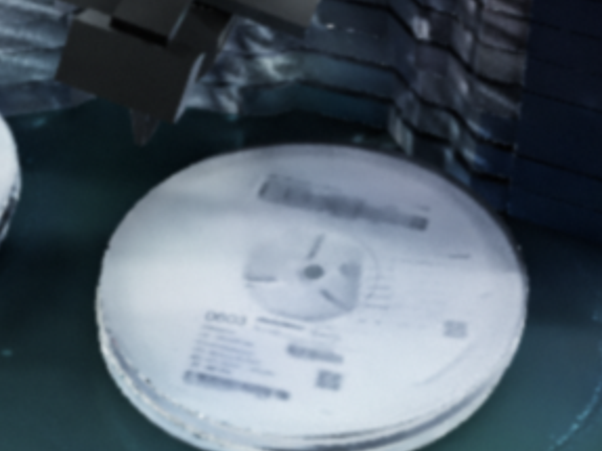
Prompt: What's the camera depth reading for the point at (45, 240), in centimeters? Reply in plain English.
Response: 65 cm, roughly.

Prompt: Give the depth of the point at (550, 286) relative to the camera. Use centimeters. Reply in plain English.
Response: Roughly 63 cm.

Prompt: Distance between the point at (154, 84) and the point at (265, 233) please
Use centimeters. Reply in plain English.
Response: Around 16 cm, point to point.

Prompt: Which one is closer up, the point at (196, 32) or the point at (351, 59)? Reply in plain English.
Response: The point at (196, 32), by the look of it.

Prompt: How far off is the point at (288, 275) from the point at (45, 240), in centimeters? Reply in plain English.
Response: The distance is about 12 cm.

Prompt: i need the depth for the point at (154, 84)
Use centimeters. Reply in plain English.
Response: Its depth is about 47 cm.

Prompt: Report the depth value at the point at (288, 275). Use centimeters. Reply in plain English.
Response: 60 cm from the camera.

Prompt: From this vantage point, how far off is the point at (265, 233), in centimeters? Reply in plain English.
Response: Maybe 62 cm.

